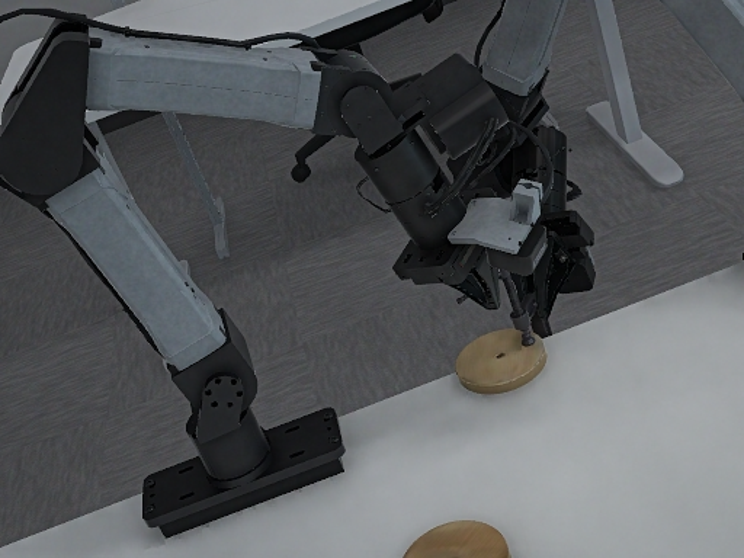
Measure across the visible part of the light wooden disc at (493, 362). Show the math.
True size ≈ 8.9 cm
Edge pixels: (457, 375), (544, 346)
Size in pixels = √((544 - 457)² + (375 - 346)²) = 92 px
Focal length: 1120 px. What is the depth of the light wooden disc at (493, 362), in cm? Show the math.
Depth = focal length · true size / size in pixels = 1120 · 8.9 / 92 = 108.3 cm
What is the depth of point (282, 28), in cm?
231.8
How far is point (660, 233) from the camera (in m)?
2.555
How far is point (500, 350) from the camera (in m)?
1.109
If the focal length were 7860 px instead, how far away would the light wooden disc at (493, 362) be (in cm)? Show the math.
Depth = focal length · true size / size in pixels = 7860 · 8.9 / 92 = 760.4 cm
